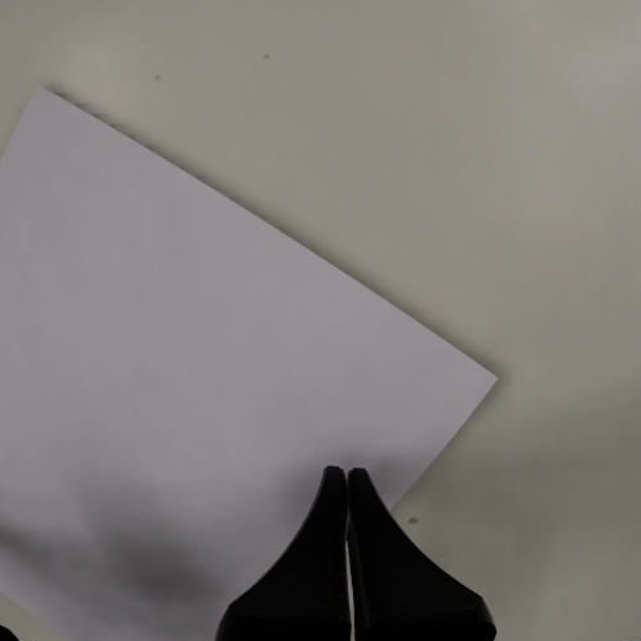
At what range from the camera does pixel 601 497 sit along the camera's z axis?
14.2cm

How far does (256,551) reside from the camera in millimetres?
152

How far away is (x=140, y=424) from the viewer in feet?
0.459

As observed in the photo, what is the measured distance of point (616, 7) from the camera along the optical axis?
9.5 centimetres

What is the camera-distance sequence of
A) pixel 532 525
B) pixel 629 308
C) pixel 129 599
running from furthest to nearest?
pixel 129 599 > pixel 532 525 > pixel 629 308

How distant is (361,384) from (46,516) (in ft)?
0.540

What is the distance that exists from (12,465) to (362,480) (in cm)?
16.1

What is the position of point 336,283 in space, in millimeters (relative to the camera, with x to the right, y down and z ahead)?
(5, -11, 124)

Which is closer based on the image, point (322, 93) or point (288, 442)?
point (322, 93)

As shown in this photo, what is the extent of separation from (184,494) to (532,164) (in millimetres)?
168

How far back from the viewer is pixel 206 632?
6.71 inches

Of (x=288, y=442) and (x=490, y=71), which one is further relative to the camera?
(x=288, y=442)

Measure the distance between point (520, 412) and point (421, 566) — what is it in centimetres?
7.8

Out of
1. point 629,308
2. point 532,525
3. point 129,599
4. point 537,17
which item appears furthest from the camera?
point 129,599

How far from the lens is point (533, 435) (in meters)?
0.136

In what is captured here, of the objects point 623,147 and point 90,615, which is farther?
point 90,615

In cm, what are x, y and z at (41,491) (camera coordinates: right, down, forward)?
(-12.9, 7.9, 15.4)

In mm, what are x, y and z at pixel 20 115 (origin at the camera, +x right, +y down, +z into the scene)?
(-112, -76, 116)

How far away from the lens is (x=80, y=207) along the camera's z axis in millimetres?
122

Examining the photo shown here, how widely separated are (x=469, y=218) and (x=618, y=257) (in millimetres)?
58

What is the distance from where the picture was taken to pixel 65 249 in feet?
0.412

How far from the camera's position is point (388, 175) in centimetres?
11.7

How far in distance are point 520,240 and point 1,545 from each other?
0.294m
